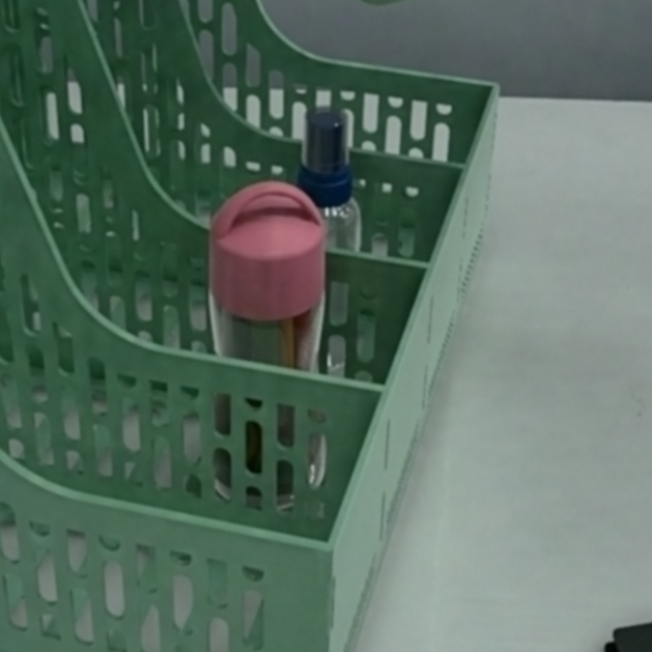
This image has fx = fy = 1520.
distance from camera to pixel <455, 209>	63.6 cm
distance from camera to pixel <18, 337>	56.7 cm
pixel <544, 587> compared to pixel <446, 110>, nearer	Pixel <544, 587>
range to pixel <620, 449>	65.5 cm
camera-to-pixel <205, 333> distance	64.8 cm
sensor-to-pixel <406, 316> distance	61.6 cm
